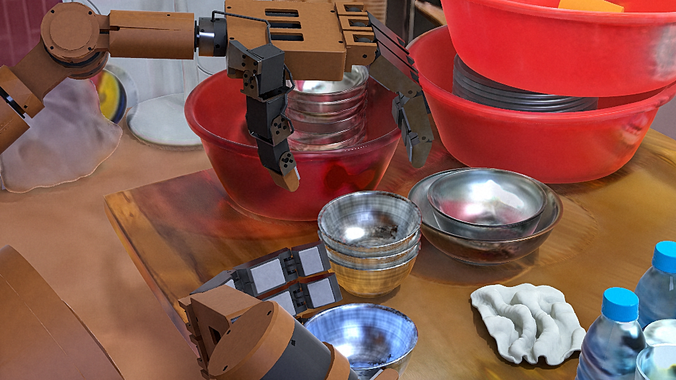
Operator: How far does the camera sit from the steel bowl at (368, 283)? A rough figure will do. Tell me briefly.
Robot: Looks like 45 in.
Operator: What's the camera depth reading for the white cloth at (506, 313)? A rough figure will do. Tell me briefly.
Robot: About 45 in.
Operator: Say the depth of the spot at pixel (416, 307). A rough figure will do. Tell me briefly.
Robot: Around 46 in.
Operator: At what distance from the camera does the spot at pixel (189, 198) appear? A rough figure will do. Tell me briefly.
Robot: 55 in from the camera.
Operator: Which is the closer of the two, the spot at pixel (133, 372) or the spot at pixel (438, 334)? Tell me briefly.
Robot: Going with the spot at pixel (438, 334).
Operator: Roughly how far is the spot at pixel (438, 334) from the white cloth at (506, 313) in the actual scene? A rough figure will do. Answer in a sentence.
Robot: My estimate is 3 in.
